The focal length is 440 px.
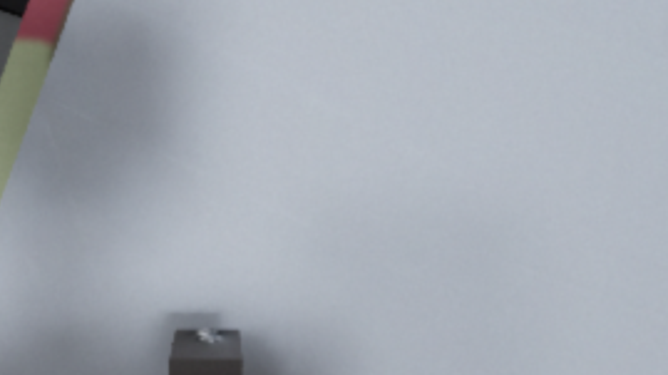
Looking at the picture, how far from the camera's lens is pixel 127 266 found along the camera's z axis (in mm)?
90

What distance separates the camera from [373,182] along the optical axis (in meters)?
0.100

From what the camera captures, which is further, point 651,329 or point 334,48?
point 651,329

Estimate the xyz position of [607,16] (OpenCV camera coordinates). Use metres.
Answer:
(0.052, -0.035, 0.105)

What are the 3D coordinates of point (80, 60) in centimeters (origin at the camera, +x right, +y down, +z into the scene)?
(-5.3, -2.7, 8.2)

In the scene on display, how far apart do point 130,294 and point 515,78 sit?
9.3cm

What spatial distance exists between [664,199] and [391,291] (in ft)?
0.194

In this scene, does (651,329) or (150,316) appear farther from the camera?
(651,329)

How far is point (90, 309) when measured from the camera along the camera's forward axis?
0.089m

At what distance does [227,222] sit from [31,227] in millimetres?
43

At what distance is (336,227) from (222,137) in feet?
0.102

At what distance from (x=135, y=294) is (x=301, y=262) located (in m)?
0.037

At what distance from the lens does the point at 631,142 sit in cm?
11.0

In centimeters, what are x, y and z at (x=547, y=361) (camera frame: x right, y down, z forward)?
(4.2, 3.7, 11.3)

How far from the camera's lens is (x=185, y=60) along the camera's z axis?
8.7 centimetres

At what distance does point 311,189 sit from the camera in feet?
0.317

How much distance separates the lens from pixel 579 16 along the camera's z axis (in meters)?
0.104

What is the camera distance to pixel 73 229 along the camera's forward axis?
8.6cm

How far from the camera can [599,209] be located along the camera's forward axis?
0.364 ft

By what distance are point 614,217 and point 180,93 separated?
95mm
